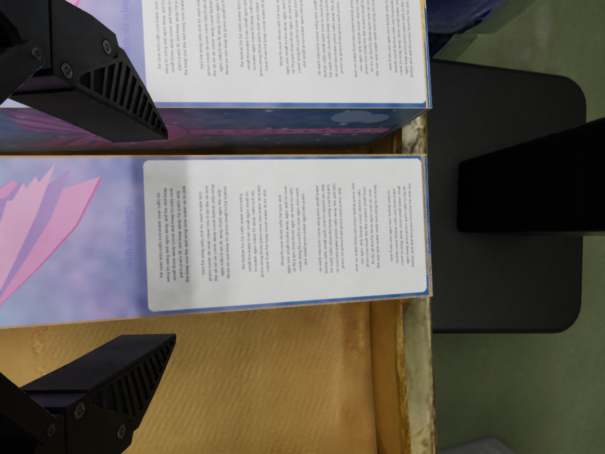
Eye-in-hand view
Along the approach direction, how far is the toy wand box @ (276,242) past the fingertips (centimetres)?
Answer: roughly 1.7 cm
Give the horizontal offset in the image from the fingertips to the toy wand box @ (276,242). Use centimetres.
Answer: right by 5.8 cm
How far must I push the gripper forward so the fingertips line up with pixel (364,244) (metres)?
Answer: roughly 0.030 m
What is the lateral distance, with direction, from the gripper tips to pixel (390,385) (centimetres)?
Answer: right by 13.3 cm
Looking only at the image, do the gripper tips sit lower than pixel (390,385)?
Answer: no
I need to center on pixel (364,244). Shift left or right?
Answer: right
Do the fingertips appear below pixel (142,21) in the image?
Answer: yes
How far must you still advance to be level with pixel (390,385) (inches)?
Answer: roughly 4.1 in
